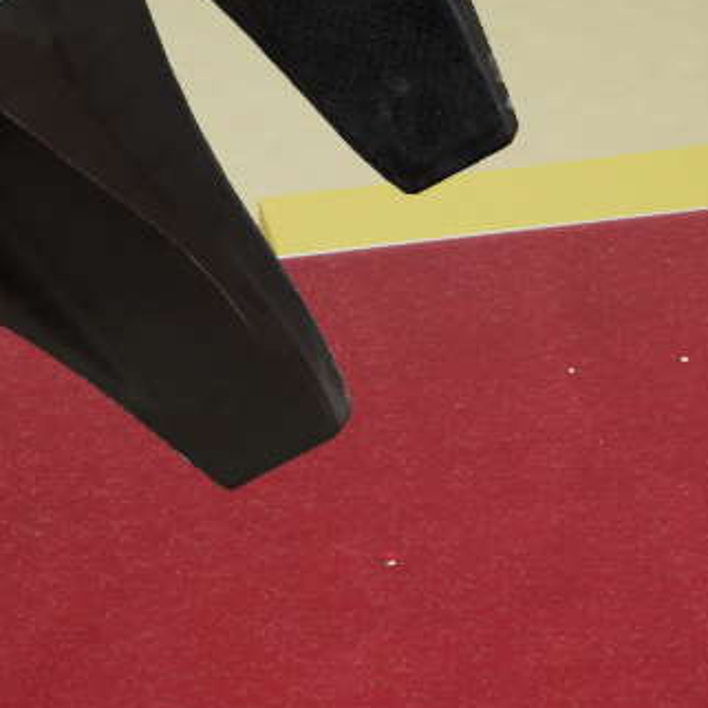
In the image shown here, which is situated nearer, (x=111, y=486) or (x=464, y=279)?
(x=111, y=486)

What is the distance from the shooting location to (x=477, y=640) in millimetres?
634

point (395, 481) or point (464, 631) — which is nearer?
point (464, 631)

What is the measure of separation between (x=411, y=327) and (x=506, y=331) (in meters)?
0.024

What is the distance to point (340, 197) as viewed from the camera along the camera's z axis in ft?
6.115

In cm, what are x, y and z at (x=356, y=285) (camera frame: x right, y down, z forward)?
(0.1, -1.8, 75.2)

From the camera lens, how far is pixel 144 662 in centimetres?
62.9

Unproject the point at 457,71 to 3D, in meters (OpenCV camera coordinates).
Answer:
(0.015, -0.040, 0.401)

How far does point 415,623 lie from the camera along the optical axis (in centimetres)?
63.9

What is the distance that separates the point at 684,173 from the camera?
1885mm

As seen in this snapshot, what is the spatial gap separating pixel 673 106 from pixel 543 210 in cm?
51.7

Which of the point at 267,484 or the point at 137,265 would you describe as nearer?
the point at 137,265

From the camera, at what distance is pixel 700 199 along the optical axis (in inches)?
73.13

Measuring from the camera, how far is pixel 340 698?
0.619m

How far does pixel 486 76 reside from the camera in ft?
1.317

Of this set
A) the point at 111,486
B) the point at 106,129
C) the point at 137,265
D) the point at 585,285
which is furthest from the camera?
the point at 585,285

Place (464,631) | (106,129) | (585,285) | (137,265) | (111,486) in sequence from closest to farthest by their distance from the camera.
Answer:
(106,129) → (137,265) → (464,631) → (111,486) → (585,285)

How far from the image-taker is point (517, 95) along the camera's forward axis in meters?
2.352

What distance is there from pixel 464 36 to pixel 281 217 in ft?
4.750

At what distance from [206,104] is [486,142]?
1.952 metres

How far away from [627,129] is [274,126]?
284 millimetres

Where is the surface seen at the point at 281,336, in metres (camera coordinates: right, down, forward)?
(-0.009, -0.002, 0.336)

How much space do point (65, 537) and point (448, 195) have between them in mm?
1215
